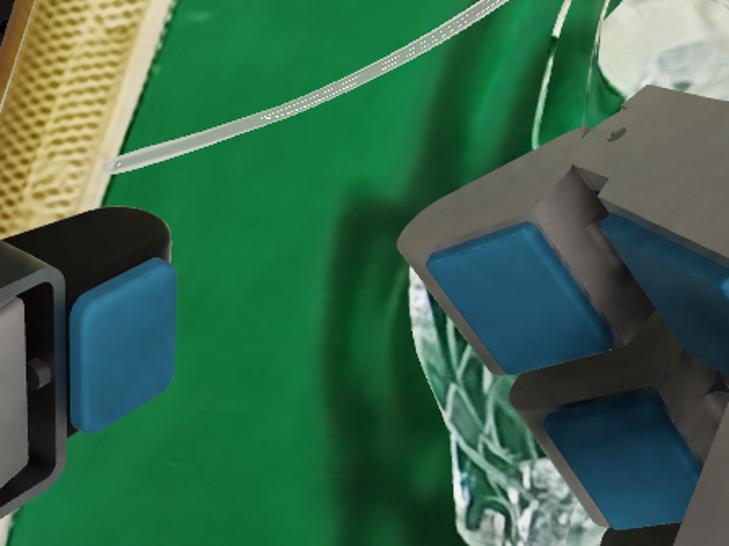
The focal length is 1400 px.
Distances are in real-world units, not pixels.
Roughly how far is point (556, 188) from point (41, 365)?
2.85 inches

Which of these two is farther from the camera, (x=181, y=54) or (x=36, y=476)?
(x=181, y=54)

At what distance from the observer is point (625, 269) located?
0.19 m

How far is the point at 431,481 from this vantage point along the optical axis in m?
0.37

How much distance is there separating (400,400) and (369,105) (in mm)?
77

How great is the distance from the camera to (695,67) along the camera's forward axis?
1.104 ft

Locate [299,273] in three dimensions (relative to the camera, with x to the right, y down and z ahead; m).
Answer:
(-0.017, 0.000, 0.359)

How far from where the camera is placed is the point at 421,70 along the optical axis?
364 millimetres

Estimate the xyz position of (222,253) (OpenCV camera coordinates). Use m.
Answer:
(-0.036, -0.005, 0.353)

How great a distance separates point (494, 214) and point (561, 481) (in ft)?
0.49

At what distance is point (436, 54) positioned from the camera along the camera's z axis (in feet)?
1.20

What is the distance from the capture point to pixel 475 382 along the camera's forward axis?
329mm

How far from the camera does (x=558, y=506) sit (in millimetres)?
327

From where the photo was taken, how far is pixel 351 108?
1.181 ft

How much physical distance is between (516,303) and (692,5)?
17.5 cm

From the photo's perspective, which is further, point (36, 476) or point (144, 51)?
point (144, 51)

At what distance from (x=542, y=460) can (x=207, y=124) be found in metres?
0.12

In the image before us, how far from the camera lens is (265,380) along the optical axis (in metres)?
0.36

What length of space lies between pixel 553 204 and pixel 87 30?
0.609ft

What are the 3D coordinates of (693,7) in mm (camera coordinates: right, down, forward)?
(81, -65, 342)
